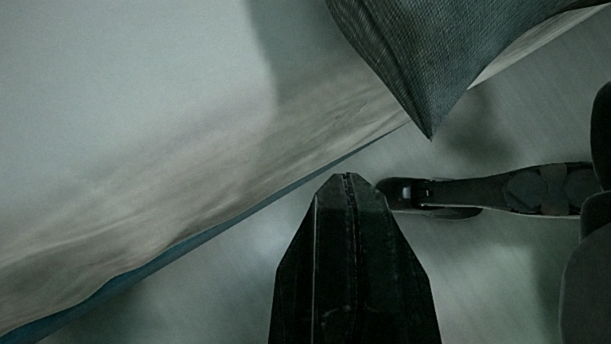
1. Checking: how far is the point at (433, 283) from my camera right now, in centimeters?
roughly 69.5 centimeters
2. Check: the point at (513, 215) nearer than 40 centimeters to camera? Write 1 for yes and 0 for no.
0
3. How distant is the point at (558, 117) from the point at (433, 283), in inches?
roughly 17.4 inches
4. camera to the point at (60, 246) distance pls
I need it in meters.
roughly 0.237 meters
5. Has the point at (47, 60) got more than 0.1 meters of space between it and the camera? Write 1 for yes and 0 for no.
1
